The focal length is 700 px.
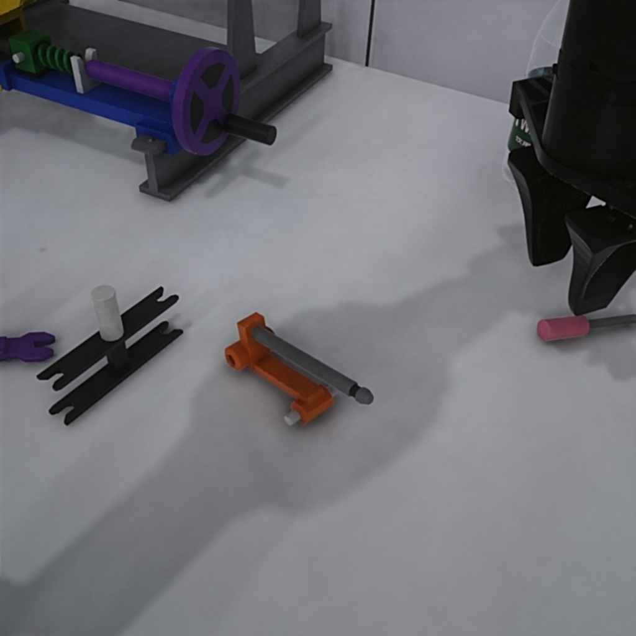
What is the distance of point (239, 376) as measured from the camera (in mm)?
397

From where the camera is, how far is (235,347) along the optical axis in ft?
1.27

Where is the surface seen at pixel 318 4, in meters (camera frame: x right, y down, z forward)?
(0.000, -0.293, 0.648)

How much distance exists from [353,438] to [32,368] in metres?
0.19

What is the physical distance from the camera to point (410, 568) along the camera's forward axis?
1.036 ft

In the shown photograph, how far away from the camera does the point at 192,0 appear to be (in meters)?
0.78

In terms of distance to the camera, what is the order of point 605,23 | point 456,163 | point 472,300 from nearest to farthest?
point 605,23 < point 472,300 < point 456,163

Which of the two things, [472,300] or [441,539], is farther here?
[472,300]

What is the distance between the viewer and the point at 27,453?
1.156 ft

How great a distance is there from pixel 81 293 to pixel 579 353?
0.31m

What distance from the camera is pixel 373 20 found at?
2.245 ft

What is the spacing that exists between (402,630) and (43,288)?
0.30m

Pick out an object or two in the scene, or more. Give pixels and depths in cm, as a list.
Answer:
- orange mechanical component (291, 382): 37.5 cm
- purple forked connector (28, 354): 39.5 cm
- wheel (202, 90): 46.2 cm
- pin (563, 330): 41.8 cm

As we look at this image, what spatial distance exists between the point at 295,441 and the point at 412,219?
0.728 ft

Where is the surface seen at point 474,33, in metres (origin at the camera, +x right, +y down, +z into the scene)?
(0.145, -0.264, 0.644)

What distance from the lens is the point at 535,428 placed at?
37.8cm

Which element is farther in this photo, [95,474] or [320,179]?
[320,179]

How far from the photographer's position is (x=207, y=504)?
1.101 ft
